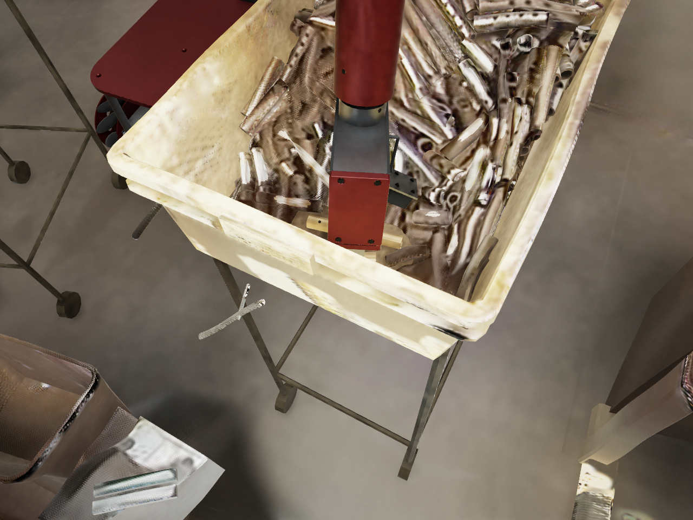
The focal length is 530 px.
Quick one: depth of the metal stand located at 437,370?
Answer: ~54.6 centimeters.
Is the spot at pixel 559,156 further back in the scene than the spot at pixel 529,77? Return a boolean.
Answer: False
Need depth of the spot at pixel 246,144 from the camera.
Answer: ~60.0 centimeters.
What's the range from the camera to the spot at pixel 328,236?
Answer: ~41.1 centimeters.
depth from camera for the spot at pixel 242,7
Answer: ~129.7 centimeters.
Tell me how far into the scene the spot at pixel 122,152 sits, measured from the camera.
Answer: ~44.0 centimeters.
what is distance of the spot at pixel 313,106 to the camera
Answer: ~58.2 centimeters.
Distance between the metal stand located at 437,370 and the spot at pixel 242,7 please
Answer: ~110.8 centimeters.
